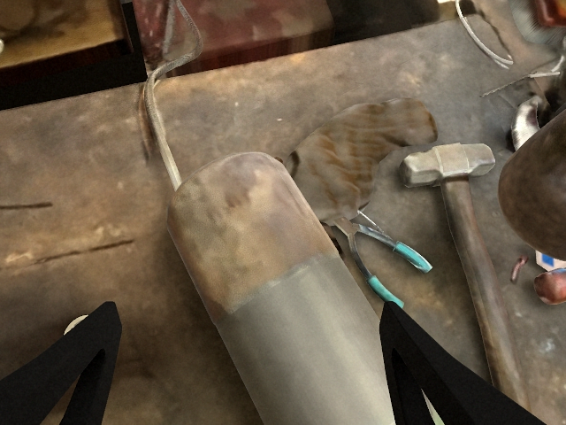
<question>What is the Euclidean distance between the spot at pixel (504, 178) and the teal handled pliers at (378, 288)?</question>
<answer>Approximately 18.0 cm</answer>
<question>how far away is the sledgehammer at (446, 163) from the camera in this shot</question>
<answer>Approximately 48.8 cm</answer>
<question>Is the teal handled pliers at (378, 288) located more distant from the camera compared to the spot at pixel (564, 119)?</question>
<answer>Yes</answer>
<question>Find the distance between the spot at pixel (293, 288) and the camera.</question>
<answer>Approximately 33.4 cm</answer>
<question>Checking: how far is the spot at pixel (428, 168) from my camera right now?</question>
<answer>Approximately 48.7 cm</answer>
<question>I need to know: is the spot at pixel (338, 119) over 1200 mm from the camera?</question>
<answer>No</answer>
